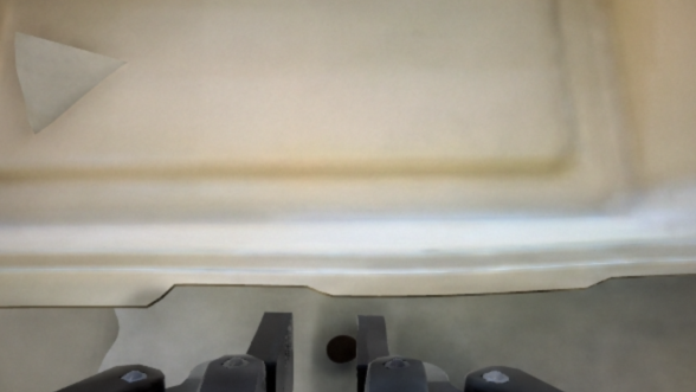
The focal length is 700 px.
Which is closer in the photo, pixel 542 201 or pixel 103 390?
pixel 103 390

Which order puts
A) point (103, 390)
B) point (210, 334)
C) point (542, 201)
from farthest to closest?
point (210, 334) → point (542, 201) → point (103, 390)

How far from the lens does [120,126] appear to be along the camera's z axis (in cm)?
19.1

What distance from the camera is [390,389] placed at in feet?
0.418

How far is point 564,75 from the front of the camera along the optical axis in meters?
0.195

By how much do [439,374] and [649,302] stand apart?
75 mm

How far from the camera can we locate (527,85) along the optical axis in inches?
7.61

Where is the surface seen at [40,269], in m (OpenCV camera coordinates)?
(-0.059, 0.014, 0.134)

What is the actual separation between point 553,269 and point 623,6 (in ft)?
0.335

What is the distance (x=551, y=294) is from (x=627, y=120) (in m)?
0.053

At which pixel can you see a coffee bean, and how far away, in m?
(345, 347), 0.197 m

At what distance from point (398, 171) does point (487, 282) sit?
62mm

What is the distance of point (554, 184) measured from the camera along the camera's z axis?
18.5 cm

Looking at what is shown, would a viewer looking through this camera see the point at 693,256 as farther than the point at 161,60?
No

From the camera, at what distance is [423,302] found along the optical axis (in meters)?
0.203

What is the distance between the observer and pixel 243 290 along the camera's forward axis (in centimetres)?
20.5

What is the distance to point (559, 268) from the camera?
130 mm

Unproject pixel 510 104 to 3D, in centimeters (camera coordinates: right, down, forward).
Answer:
(4.5, -2.5, 19.1)
